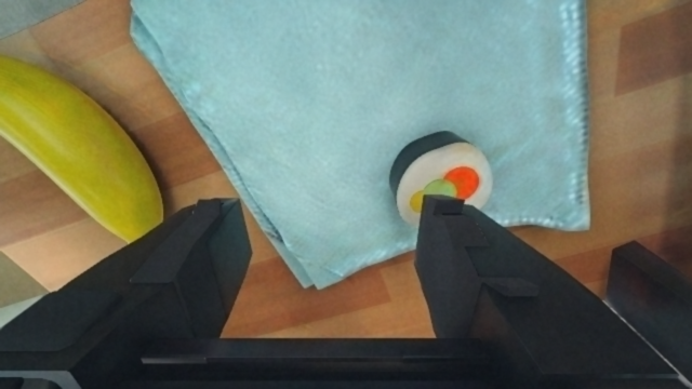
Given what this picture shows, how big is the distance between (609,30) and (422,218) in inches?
4.63

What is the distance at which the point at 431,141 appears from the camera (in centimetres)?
10.5

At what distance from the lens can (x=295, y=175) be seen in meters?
0.122

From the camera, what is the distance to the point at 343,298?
173mm

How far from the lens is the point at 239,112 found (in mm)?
109

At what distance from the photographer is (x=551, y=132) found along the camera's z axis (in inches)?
4.40

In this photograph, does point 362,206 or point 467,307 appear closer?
point 467,307

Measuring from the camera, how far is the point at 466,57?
0.101 metres

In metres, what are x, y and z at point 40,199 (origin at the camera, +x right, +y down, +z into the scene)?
(-0.158, 0.003, 0.137)

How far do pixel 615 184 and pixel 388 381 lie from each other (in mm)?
173

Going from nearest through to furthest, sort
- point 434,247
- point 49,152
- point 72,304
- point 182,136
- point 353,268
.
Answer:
point 72,304, point 434,247, point 49,152, point 182,136, point 353,268

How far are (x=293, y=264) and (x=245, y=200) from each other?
4.6cm

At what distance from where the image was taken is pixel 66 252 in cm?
15.3

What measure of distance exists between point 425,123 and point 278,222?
8.3cm

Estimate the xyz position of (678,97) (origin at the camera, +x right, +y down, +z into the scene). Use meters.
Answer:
(0.150, -0.044, 0.120)

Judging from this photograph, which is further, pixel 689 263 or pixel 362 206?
pixel 689 263

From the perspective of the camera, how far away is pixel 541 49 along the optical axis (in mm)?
99
